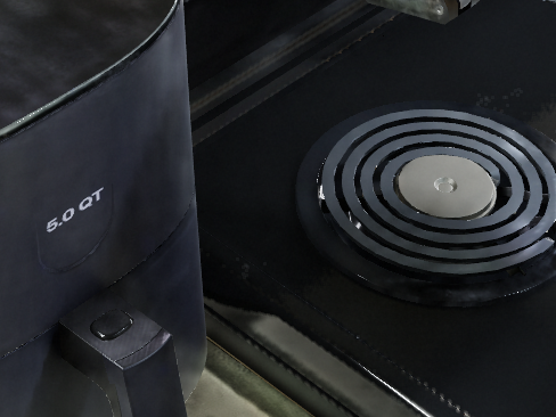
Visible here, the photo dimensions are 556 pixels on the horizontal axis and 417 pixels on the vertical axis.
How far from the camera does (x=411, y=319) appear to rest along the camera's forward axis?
106.3 centimetres

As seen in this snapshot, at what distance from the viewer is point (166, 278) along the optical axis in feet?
3.183

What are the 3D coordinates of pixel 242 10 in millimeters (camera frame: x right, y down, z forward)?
(-23, -126, 1179)

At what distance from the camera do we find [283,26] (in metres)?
1.225

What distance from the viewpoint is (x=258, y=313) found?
1069 mm

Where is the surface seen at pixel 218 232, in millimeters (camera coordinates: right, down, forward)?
(-36, 15, 1109)

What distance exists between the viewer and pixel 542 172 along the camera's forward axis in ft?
3.752

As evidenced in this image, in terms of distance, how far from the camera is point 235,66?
3.955 ft

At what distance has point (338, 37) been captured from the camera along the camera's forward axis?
1240 mm

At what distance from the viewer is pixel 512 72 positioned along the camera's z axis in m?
1.233

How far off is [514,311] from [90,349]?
0.286 meters

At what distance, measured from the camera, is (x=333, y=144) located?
1164 millimetres

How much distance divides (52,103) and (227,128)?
357 millimetres

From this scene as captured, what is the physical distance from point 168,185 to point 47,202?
9.4 centimetres

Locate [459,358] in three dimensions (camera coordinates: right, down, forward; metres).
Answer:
(0.102, 0.084, 1.043)

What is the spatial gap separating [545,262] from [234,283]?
184mm

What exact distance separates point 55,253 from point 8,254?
3.2cm

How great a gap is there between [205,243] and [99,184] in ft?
0.712
